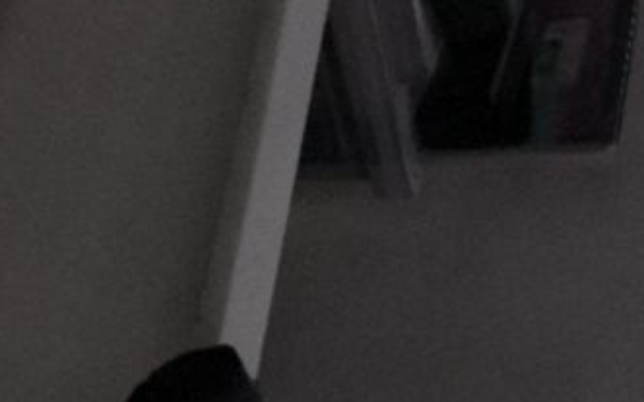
- Does the surface at (88,197) sit beyond the 0.08 meters mark from the camera? Answer yes or no.
- yes
- Measure how far the thin rectangular panel seen at (493,92) and the surface at (462,55) are from each other. No need to be exact.
- approximately 0.06 meters
- When you look at this picture and think about how far things are from the camera, which would you say is nearer, the surface at (20,179) or the thin rectangular panel seen at (493,92)?
- the surface at (20,179)
- What depth does the camera see the surface at (16,80) at? No need to be exact.
- approximately 0.19 meters
- Work out how far the surface at (334,41) is from the camera's viewpoint. No need to be exact.
- approximately 0.79 meters
- Need depth of the surface at (462,55) from the camera. No need to be exact.
- approximately 0.91 meters
- am i right that the surface at (245,123) is further from camera than the surface at (61,189)
Answer yes or no.
- no
